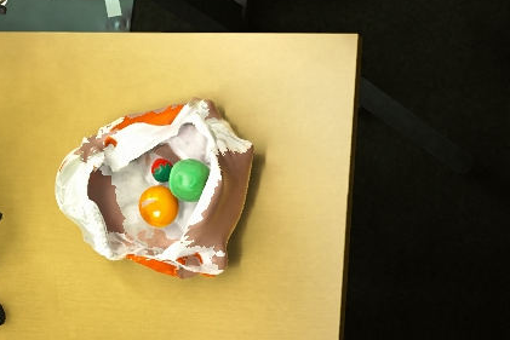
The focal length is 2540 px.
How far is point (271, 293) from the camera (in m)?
4.411
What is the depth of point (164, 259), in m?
4.360
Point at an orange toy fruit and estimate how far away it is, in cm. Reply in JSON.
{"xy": [158, 213], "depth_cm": 444.2}
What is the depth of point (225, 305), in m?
4.436
